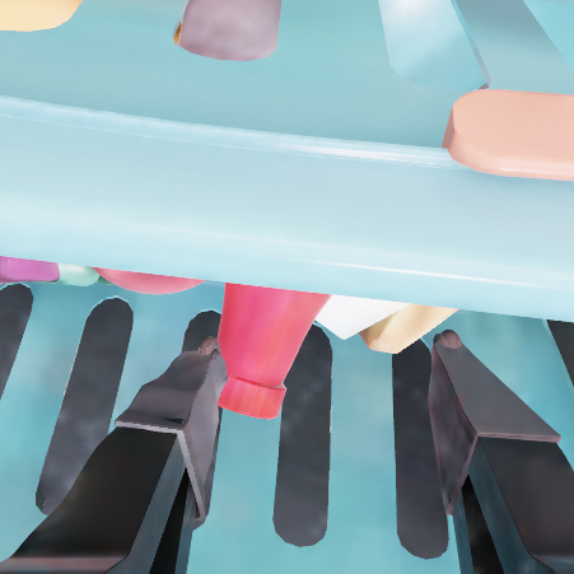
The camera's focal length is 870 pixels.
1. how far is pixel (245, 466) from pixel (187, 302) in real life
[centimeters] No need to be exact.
~5 cm
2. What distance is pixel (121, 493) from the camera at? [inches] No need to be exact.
~5 in
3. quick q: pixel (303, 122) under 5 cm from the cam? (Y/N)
N
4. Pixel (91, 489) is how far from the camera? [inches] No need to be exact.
~5 in
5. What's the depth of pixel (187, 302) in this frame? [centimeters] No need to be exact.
~27 cm
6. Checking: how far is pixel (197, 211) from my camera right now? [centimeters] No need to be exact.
~8 cm
